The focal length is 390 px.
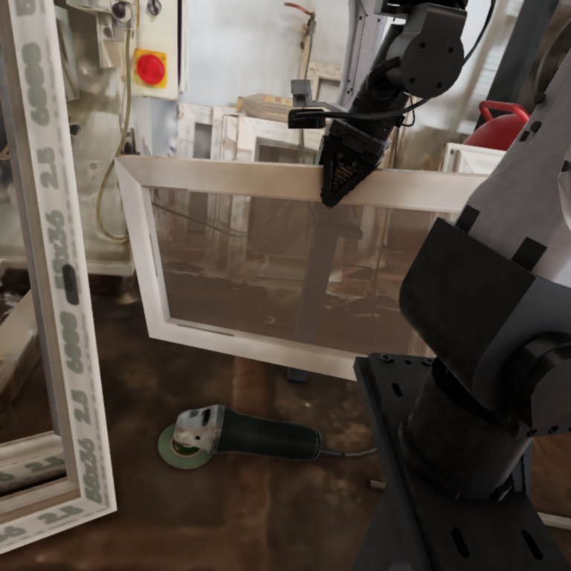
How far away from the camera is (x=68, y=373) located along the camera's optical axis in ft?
1.700

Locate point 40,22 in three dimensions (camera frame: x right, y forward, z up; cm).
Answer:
(-27.5, 43.9, 29.5)

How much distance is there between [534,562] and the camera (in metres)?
0.198

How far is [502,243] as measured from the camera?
0.549ft

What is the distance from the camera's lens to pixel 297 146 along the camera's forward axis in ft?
4.173

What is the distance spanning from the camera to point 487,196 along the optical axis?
179mm

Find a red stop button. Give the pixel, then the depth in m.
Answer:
(146, 67), 0.906 m

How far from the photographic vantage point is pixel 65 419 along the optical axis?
55.2cm

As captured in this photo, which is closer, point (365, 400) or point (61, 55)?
point (365, 400)

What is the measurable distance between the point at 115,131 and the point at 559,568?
1.026 meters

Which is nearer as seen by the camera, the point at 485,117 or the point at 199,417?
the point at 199,417

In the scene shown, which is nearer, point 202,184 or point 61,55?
point 202,184

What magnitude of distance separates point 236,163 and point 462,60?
0.292 m

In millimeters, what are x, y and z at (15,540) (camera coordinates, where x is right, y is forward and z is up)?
(-360, 521, -339)

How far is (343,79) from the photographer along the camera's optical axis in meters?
0.623

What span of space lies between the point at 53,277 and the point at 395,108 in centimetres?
45.7

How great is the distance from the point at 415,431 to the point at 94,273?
100.2 centimetres

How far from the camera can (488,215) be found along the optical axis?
17.7cm
